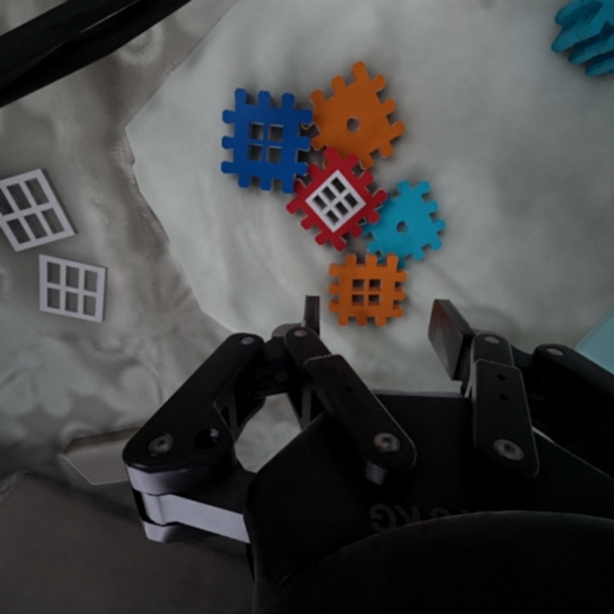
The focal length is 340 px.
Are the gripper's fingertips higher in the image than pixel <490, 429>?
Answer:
yes
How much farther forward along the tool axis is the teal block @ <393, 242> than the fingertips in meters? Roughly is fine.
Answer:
0.05 m
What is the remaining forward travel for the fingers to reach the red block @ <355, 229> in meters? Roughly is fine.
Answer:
0.05 m
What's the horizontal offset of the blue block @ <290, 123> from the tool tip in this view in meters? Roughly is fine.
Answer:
left by 0.04 m
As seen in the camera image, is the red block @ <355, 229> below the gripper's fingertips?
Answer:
no
